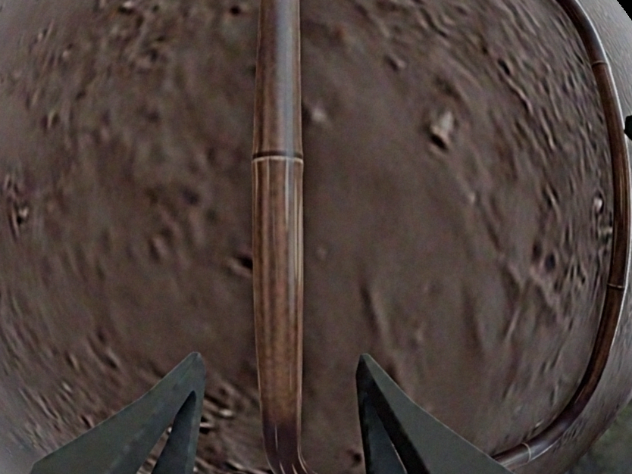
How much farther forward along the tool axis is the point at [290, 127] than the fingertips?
It's 0.050 m.
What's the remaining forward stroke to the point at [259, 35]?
About 0.072 m along the axis.
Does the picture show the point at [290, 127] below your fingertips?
No.
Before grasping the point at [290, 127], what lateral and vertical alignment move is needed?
You'd go 0.004 m to the right and 0.082 m up.
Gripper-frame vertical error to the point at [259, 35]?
0.129 m up relative to the gripper axis.
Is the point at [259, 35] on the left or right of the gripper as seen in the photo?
Left, as far as I can tell.
